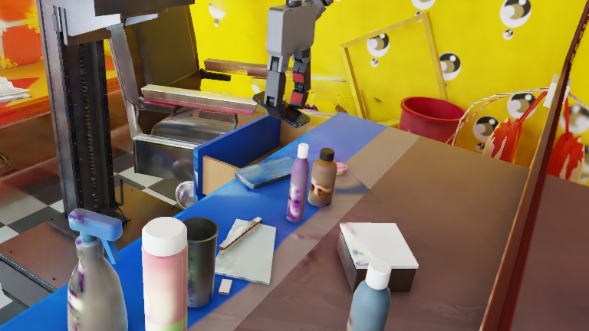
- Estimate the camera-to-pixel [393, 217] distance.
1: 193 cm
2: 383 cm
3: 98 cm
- 3
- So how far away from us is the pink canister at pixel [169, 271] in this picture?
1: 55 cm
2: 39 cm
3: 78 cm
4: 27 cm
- 1
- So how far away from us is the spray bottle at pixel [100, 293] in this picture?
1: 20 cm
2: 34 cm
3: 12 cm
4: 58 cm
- 4
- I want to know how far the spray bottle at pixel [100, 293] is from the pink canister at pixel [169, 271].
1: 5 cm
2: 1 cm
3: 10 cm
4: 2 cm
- 3
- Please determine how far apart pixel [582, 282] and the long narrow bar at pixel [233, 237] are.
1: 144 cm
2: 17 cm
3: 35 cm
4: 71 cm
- 4
